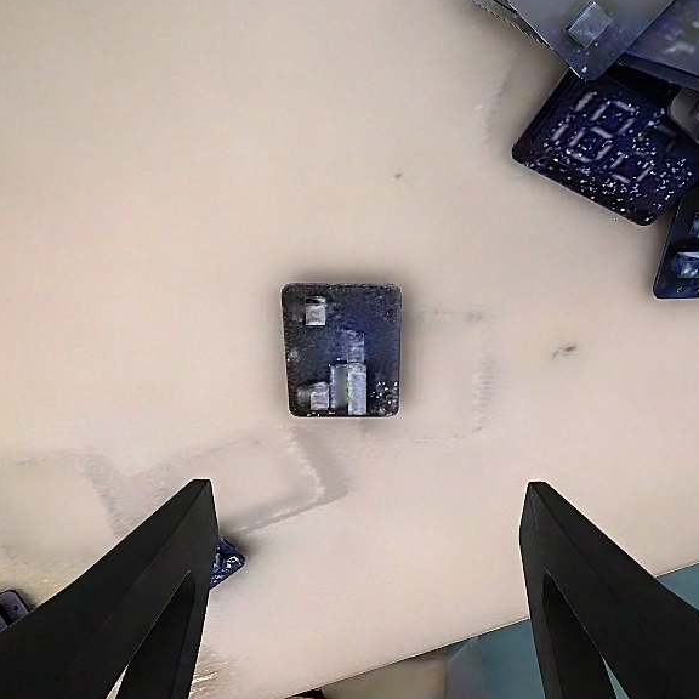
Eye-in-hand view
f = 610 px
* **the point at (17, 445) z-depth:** 202 mm
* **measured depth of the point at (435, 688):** 1203 mm
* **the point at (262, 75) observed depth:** 143 mm
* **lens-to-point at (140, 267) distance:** 169 mm
